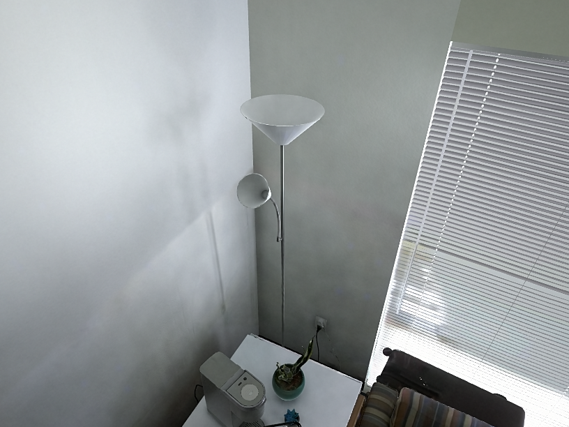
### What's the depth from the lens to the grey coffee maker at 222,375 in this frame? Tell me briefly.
1.49 meters.

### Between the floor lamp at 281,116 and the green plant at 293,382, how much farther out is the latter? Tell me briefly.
About 0.27 meters further away.

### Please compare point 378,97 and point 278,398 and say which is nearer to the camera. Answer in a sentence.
Point 378,97 is in front.

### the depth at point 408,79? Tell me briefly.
1.37 meters or so.

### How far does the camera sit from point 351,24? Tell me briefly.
Estimated at 1.37 meters.

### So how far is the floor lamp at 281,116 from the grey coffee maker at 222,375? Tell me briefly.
Around 0.98 meters, point to point.

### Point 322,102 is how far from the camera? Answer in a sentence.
The depth is 1.57 meters.

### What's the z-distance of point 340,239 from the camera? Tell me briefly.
Roughly 1.90 meters.

